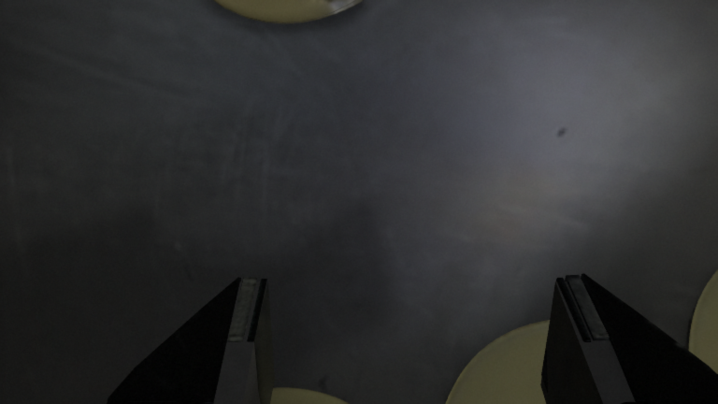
### Point x=546, y=369 or point x=297, y=391: which one is farther away from the camera? Answer in a sentence.
Point x=297, y=391 is the farther one.

### For this image, is the camera closer to point x=502, y=400 or not, when compared with point x=651, y=342? (Y/N)
N.

### Which is closer to the camera if you compare point x=634, y=397 and point x=522, y=351? Answer in a sentence.
It's point x=634, y=397.

### camera to point x=491, y=381 distance pls
No need to be exact. Tell me briefly.
Estimated at 25 centimetres.

### How far is point x=491, y=381 away from point x=651, y=342? No need to be exact. Tell me briefly.
Close to 12 centimetres.

### In three-dimensional space, how far apart are point x=522, y=351 and point x=546, y=369? No need to be exact. Tell me briefly.
roughly 9 centimetres

